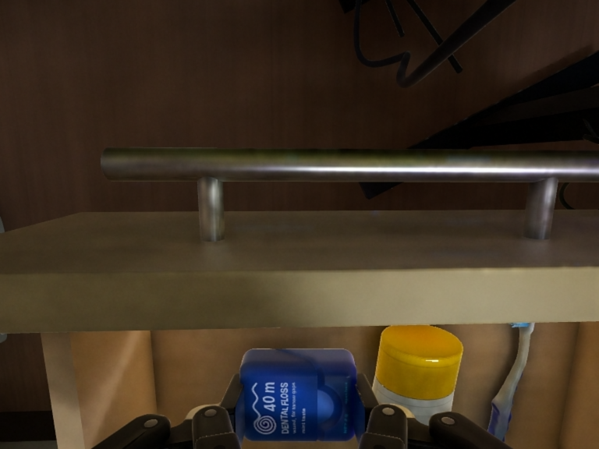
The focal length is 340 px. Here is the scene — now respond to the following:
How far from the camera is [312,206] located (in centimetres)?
88.1

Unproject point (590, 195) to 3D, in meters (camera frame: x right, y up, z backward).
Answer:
(0.782, 0.079, -0.909)

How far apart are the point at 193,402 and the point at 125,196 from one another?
0.772 m

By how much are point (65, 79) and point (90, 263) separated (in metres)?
0.922

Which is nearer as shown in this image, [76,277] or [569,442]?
[76,277]

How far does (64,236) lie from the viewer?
13.3 centimetres

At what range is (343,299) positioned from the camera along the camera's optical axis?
0.096m

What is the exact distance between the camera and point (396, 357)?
6.84 inches

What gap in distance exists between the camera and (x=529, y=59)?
2.742ft

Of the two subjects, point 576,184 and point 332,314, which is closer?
point 332,314

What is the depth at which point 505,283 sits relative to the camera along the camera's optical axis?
9.7 cm

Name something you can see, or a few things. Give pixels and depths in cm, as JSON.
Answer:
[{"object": "blue case", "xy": [310, 387], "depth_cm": 14.5}]

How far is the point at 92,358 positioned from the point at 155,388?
7.9 centimetres

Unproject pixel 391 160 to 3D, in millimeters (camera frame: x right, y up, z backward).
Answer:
(32, 23, -119)

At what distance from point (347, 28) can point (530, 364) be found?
81.1cm

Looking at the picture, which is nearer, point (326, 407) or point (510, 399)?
point (326, 407)

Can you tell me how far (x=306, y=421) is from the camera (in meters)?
0.148

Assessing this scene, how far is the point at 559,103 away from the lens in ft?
1.906
